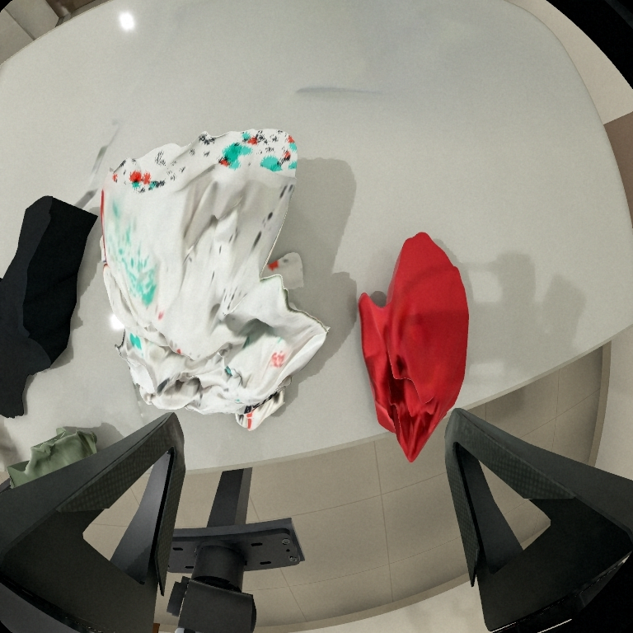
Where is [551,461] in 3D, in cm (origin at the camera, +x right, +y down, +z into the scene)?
(5.8, 3.5, 5.2)

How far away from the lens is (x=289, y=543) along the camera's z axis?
0.301 m

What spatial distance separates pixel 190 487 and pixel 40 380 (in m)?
1.082

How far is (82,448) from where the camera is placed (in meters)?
0.287

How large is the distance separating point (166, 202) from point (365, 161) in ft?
0.842

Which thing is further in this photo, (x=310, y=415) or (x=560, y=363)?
(x=560, y=363)

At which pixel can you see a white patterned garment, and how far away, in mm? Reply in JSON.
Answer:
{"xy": [208, 350], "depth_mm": 252}

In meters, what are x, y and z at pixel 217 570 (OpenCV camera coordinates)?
(-0.112, 0.286, 0.243)

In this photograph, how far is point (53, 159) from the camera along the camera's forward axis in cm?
30.0

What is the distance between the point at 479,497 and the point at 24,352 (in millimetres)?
522

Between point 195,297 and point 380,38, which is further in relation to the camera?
point 380,38

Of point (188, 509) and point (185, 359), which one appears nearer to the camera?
point (185, 359)

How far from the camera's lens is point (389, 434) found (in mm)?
388

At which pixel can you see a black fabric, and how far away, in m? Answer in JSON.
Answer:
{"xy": [52, 230], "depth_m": 0.238}

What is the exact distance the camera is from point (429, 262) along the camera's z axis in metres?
0.305

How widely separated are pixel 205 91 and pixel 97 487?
46.5 centimetres

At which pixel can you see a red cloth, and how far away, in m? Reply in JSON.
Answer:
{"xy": [405, 346], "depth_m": 0.310}

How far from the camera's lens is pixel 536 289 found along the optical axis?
407 mm

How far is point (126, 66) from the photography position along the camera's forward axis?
30.1 cm

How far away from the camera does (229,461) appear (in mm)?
366
